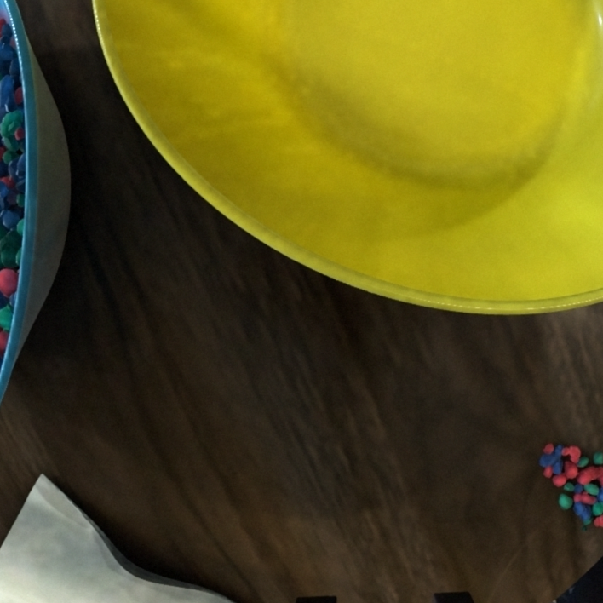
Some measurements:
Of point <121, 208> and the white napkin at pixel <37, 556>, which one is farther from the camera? the white napkin at pixel <37, 556>
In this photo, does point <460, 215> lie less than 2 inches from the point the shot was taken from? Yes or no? no
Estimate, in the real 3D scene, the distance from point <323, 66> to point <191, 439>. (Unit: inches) about 5.5 inches
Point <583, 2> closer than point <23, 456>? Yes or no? yes
